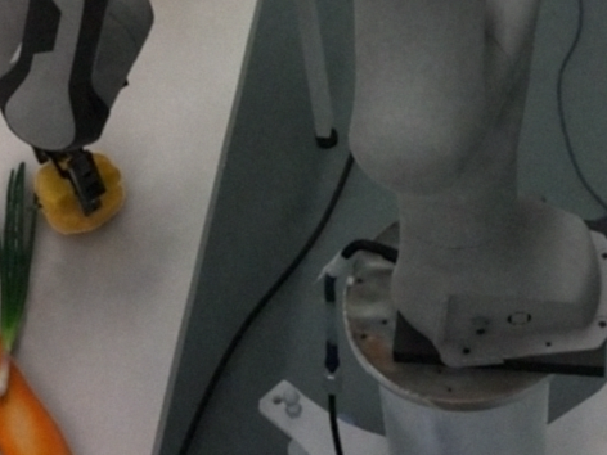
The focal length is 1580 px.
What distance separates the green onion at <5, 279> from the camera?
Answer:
Roughly 1.62 metres
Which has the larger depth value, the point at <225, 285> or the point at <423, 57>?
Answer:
The point at <225, 285>
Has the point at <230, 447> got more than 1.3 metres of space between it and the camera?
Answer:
Yes
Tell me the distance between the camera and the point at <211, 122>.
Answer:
Roughly 1.74 metres
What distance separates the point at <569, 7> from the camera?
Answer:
Roughly 2.80 metres
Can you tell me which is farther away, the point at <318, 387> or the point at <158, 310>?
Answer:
The point at <318, 387>
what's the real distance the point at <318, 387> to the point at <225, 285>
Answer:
Roughly 0.25 metres
